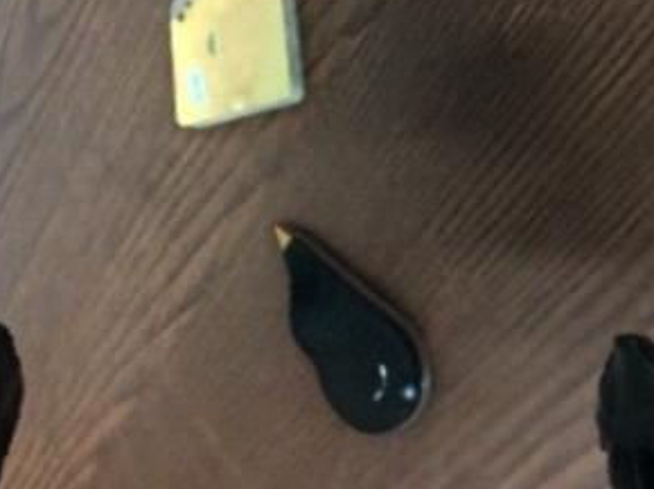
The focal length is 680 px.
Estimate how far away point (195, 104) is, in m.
0.349
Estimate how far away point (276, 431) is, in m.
0.319
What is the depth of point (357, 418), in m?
0.271
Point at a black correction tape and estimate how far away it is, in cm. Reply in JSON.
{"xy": [357, 370], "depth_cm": 27.1}
